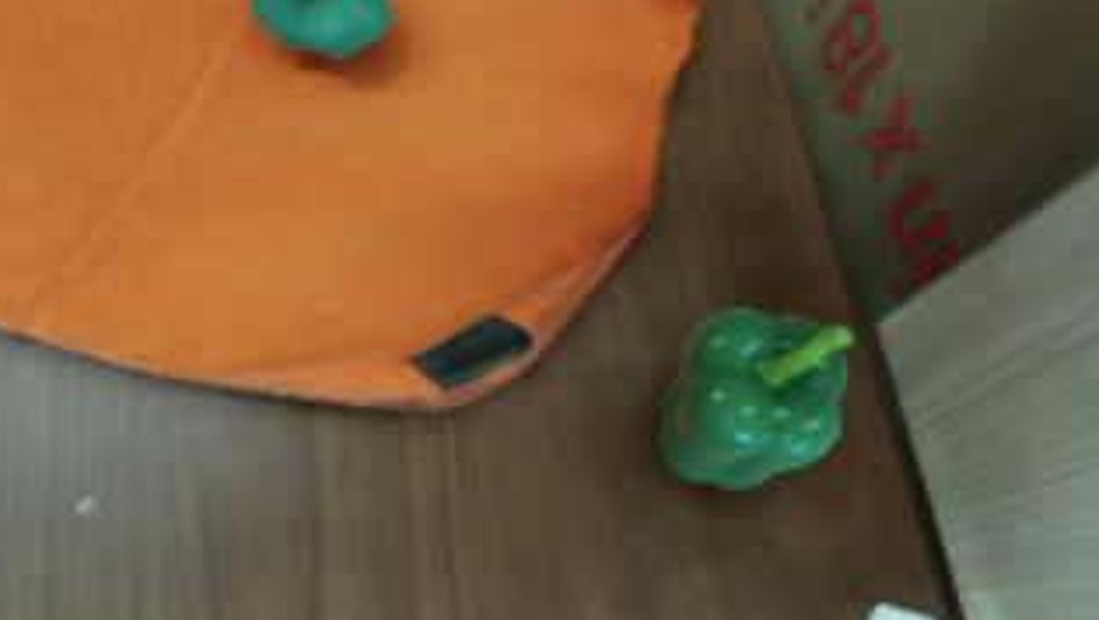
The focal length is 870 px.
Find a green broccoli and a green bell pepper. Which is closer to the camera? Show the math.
Green broccoli: at (292, 5), depth ≈ 31.6 cm
Green bell pepper: at (757, 380), depth ≈ 24.4 cm
Compare the depths: 24.4 < 31.6
Answer: green bell pepper
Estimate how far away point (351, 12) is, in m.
0.314
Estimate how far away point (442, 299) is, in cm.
30.3
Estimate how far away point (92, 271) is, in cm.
29.5
